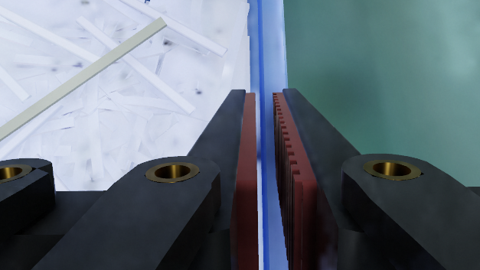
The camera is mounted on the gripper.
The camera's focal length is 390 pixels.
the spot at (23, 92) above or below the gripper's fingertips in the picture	Above.
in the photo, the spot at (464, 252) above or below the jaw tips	Below.
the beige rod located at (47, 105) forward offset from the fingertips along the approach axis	2.6 centimetres.
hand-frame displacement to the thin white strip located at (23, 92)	9.1 centimetres left, 0.6 centimetres up, 2.6 centimetres forward.
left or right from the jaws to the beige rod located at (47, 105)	Left.
